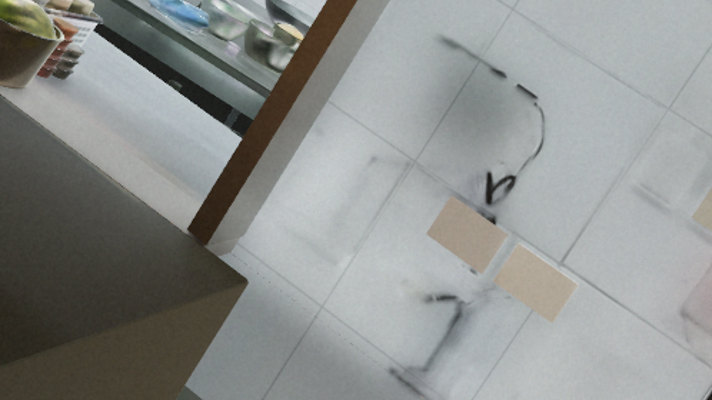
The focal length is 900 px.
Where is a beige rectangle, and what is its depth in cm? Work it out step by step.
Location: (534, 290)
Endpoints: (504, 261), (566, 304)
Size in the image = √((566 − 504)² + (304 − 261)²) = 75 px
Physical size ≈ 12.0 cm
Distance = focal length × physical size / size in the image = 900 × 12.0 / 75 = 144.0 cm
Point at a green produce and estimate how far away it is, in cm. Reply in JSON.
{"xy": [25, 12], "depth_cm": 157.2}
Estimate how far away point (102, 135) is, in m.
1.653
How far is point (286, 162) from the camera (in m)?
1.565
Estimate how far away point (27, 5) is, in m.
1.588
